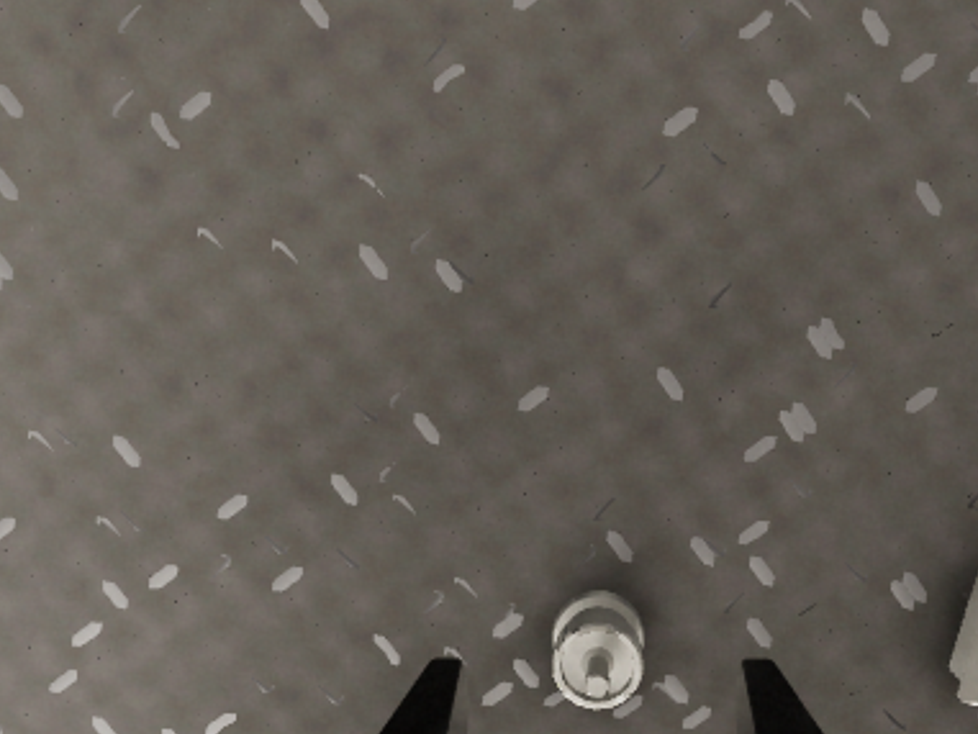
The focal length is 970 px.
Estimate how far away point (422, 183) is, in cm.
14.6
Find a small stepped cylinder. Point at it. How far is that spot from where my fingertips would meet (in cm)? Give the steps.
Where the fingertips would meet: at (602, 682), depth ≈ 12.9 cm
Small stepped cylinder: at (604, 671), depth ≈ 14.0 cm
Forward = object depth - fingertip depth = 14.0 - 12.9 = 1.1 cm
Right of the fingertips ≈ 0.0 cm
Down from the fingertips ≈ 0.1 cm
Straight-line distance = √(forward² + right² + down²) = √(1.1² + 0.0² + 0.1²) = 1.1 cm
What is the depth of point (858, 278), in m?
0.149
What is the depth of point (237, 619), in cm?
15.8
